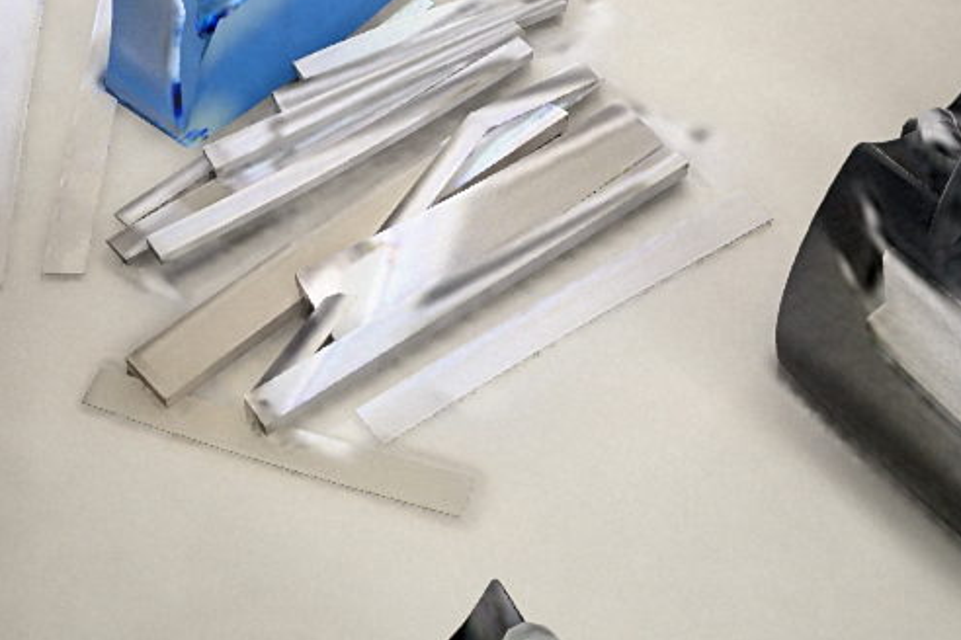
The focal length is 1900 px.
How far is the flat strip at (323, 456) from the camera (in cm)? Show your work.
Physical size ≈ 17.1 cm
Edges: (90, 387), (466, 498)
Apparent size = sqrt((466 - 90)^2 + (498 - 387)^2) = 392 px
Distance = focal length * physical size / apparent size = 1900 * 17.1 / 392 = 82.9 cm
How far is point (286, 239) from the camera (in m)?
0.881
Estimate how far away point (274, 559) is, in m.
0.766
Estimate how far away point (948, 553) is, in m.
0.758
